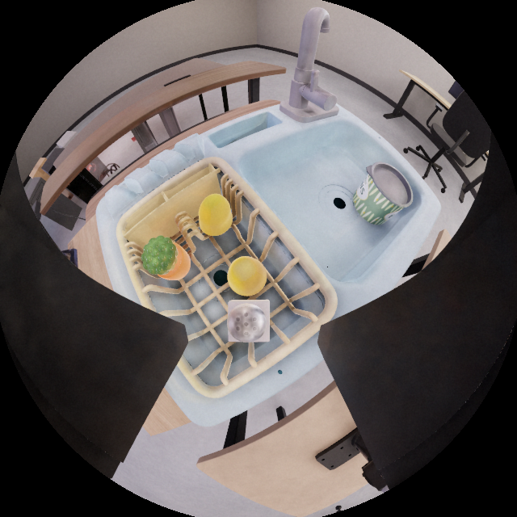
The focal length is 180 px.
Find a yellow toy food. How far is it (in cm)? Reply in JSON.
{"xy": [254, 274], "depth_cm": 14.9}
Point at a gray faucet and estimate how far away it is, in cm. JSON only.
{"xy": [322, 101], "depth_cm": 14.4}
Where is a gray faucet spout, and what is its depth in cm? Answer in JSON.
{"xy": [303, 70], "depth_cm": 12.7}
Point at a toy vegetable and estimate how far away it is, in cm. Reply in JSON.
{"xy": [163, 256], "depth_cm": 12.6}
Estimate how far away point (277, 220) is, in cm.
13.8
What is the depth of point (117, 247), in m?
0.142
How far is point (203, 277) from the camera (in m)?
0.191
